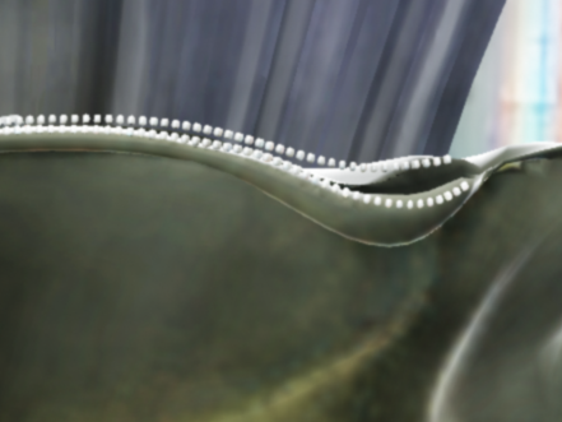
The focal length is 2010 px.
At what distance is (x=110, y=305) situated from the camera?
43.2 centimetres

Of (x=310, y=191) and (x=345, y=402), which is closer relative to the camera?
(x=310, y=191)

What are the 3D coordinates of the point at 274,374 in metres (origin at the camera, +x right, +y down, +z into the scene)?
(-0.001, 0.036, 0.442)

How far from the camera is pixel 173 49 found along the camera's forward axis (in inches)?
56.01

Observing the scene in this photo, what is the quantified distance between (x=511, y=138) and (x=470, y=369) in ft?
3.640

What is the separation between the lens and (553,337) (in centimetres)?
41.8

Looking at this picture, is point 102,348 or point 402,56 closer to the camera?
point 102,348

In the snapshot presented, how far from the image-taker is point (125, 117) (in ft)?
4.711

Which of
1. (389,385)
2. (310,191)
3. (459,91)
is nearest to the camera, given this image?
(310,191)

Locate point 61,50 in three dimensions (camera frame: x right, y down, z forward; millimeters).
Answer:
(-157, -115, 1440)

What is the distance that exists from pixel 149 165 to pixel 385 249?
53 millimetres

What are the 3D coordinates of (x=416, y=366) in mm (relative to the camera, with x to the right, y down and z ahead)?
(31, 36, 465)

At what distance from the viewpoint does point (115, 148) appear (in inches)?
16.78

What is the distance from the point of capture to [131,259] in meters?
0.430

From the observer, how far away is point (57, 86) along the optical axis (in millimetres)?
1444

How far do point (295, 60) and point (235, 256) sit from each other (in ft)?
3.272

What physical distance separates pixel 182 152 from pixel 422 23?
0.988 m

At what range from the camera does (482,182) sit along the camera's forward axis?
16.76 inches

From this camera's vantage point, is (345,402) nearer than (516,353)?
No

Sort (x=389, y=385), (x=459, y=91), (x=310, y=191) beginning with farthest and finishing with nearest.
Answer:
(x=459, y=91), (x=389, y=385), (x=310, y=191)

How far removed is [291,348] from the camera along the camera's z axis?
1.436 ft

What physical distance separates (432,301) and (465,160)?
0.036 m

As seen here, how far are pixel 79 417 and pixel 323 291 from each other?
6.0 centimetres
